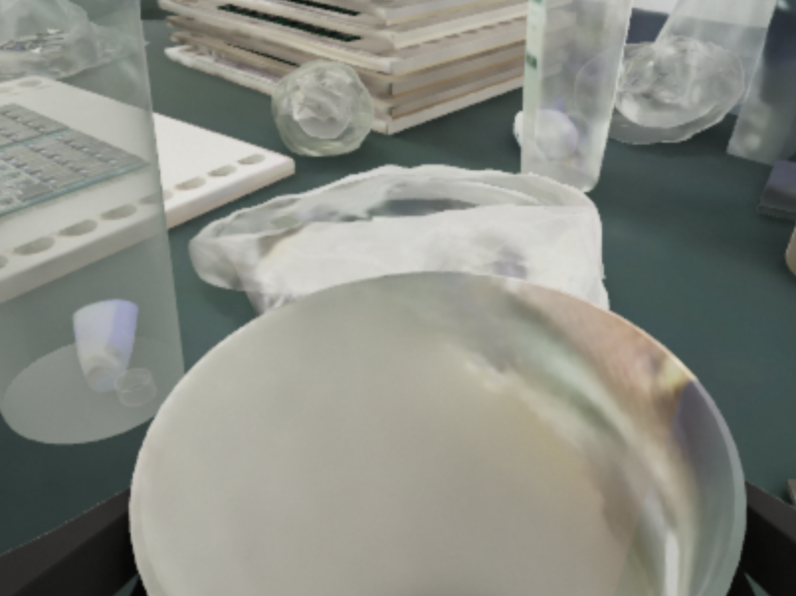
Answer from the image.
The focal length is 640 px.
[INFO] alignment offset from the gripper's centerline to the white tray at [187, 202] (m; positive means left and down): (+0.17, +0.05)
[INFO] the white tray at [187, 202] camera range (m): 0.43
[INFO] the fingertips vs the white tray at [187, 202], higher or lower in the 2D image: lower
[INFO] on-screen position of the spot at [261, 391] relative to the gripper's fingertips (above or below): above
